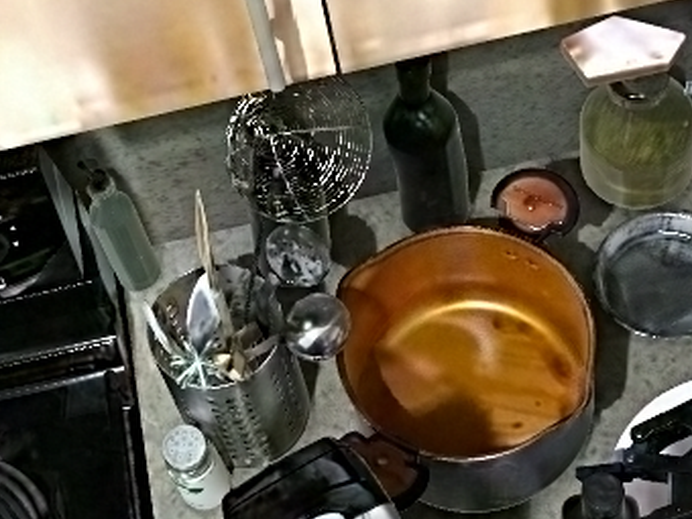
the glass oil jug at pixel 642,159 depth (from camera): 1.76 meters
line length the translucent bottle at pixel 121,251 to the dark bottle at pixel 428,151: 0.31 meters
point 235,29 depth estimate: 1.18 meters
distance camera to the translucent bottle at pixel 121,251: 1.79 meters
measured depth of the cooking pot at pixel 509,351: 1.79 meters
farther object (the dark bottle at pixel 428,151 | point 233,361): the dark bottle at pixel 428,151
